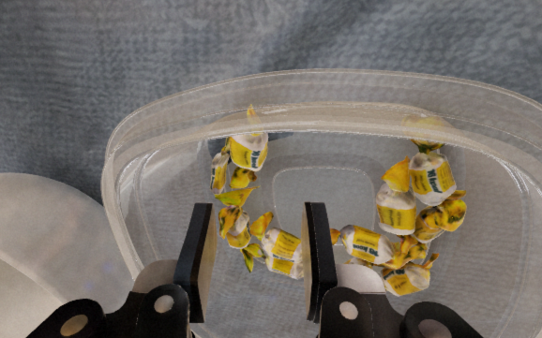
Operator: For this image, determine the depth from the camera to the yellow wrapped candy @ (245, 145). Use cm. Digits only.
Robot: 15
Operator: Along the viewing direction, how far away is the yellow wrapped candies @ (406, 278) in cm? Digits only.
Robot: 18
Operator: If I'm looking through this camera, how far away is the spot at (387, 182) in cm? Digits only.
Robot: 14
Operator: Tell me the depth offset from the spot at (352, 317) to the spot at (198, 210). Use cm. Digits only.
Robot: 4
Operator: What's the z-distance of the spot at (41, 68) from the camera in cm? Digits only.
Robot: 18
